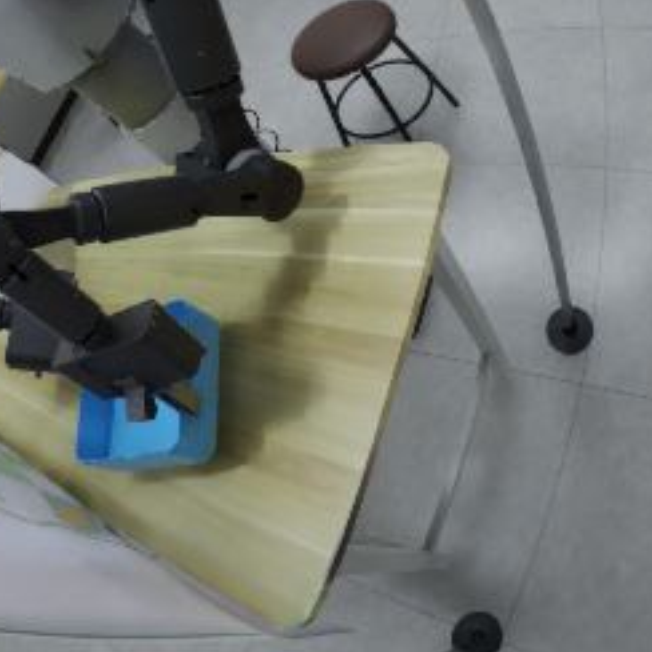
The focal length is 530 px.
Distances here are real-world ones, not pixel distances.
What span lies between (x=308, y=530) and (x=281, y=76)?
6.780ft

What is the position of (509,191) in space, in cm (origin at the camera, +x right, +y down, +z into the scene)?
(52.4, -37.6, 141.6)

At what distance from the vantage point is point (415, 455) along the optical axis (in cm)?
127.1

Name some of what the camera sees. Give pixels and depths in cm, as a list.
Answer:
- stool (343, 36): 127.6 cm

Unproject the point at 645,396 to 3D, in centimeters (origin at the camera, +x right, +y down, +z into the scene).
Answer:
(73.0, 14.3, 105.6)

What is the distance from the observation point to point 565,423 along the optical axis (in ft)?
3.699

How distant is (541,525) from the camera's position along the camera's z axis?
41.92 inches

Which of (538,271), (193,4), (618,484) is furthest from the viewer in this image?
(538,271)

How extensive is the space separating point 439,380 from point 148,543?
87.6cm

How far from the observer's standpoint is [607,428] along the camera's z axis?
1.074 meters

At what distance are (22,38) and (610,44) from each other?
165.6 cm

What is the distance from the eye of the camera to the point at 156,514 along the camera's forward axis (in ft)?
2.088

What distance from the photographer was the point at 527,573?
40.70 inches

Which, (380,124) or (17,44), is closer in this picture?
(17,44)

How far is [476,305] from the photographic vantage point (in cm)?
94.5

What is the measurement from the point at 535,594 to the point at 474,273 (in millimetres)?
801

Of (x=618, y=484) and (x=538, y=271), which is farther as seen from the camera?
(x=538, y=271)

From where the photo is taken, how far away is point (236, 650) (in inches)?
49.51
